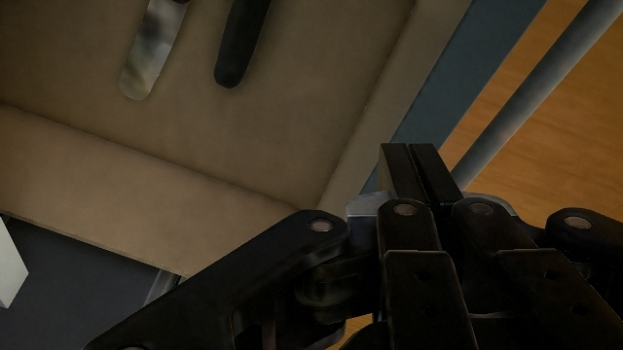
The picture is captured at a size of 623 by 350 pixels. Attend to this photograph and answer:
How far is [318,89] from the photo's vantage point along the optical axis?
48.0 cm

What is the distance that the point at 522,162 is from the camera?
5.166 ft

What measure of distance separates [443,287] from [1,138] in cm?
61.6

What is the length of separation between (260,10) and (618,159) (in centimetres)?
132.9

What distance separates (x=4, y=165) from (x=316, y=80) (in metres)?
0.340

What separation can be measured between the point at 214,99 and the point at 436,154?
39.1 centimetres

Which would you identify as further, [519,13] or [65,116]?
[65,116]

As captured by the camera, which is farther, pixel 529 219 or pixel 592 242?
pixel 529 219

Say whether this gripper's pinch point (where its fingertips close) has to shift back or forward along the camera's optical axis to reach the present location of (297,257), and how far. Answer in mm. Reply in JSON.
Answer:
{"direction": "back", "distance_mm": 62}

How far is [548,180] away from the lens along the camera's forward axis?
160.3 centimetres

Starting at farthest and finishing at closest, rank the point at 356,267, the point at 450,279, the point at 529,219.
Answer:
1. the point at 529,219
2. the point at 356,267
3. the point at 450,279

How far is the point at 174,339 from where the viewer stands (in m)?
0.089

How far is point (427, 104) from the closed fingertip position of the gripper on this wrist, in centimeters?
9.6

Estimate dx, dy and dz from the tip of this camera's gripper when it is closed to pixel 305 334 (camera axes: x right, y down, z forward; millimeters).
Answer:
(-28, 33, -48)

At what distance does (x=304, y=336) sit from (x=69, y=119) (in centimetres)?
56.3

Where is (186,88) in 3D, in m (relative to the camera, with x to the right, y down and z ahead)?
(-0.110, -0.076, 0.526)

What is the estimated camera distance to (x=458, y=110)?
25.8cm

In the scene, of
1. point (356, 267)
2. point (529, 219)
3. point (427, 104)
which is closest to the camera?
point (356, 267)

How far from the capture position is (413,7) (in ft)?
1.282

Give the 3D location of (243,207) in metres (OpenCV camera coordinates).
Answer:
(-0.071, 0.034, 0.627)

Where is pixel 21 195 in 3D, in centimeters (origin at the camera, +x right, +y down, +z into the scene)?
(-28.2, 2.0, 58.2)

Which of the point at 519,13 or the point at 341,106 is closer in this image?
the point at 519,13

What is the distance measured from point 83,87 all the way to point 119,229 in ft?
0.465

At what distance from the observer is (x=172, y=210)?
1.995 feet

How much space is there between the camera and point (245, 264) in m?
0.107

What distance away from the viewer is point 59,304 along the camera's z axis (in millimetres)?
586

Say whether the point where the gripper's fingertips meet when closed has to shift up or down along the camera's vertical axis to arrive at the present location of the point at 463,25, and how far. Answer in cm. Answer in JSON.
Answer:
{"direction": "up", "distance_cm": 5.6}
